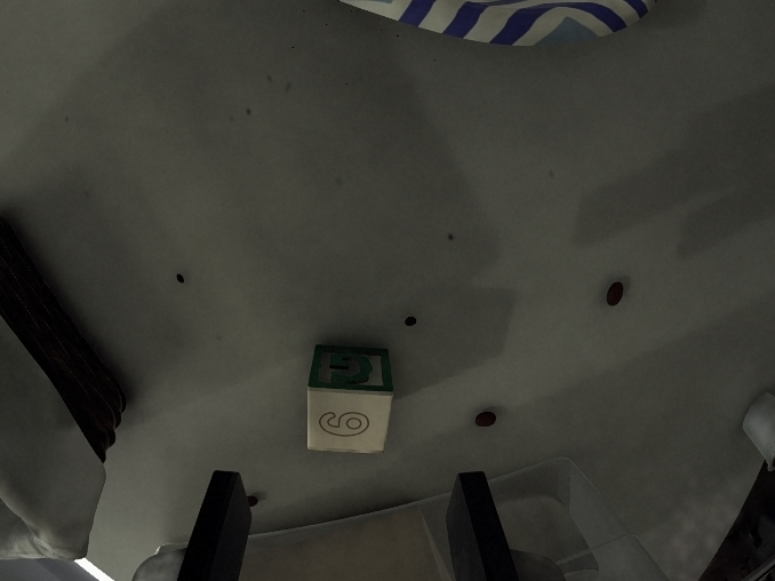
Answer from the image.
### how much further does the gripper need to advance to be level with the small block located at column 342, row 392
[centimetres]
3.6 cm ahead.

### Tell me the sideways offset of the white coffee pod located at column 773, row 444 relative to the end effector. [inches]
I'd say 11.8 in right.

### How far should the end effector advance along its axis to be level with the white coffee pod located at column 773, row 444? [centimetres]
That'd be 2.6 cm.

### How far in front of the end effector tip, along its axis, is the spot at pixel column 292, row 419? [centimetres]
6.6 cm in the pointing direction.

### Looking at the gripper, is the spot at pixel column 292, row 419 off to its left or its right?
From what I can see, left.

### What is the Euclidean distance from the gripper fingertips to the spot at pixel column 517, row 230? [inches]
4.2 in.

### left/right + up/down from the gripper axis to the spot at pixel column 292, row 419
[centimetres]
The gripper should go 2.7 cm left and 3.2 cm down.

